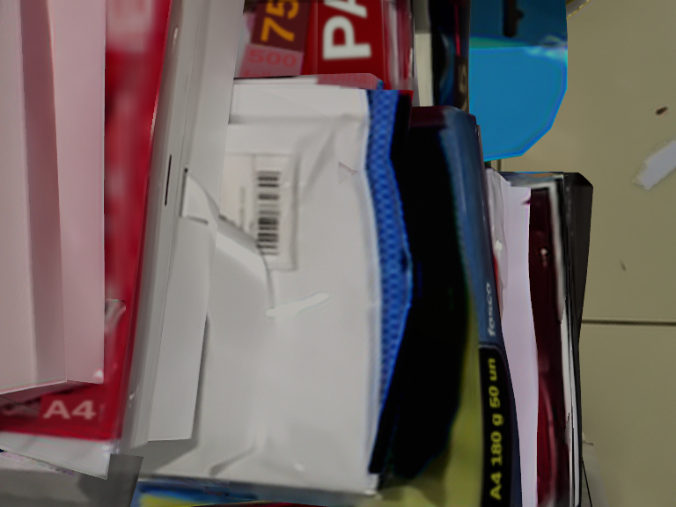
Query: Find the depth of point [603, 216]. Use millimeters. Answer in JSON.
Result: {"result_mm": 1209}
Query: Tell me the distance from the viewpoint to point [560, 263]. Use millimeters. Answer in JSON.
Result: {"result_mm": 594}
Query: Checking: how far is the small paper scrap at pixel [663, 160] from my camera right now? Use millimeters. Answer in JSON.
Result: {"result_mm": 1189}
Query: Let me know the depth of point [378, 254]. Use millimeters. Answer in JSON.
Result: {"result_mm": 537}
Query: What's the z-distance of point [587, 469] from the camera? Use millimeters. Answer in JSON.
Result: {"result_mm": 1040}
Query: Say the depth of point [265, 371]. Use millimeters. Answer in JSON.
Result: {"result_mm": 554}
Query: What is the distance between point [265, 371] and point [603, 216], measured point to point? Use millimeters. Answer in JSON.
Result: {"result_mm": 766}
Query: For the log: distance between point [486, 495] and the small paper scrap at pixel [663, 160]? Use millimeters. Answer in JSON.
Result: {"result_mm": 790}
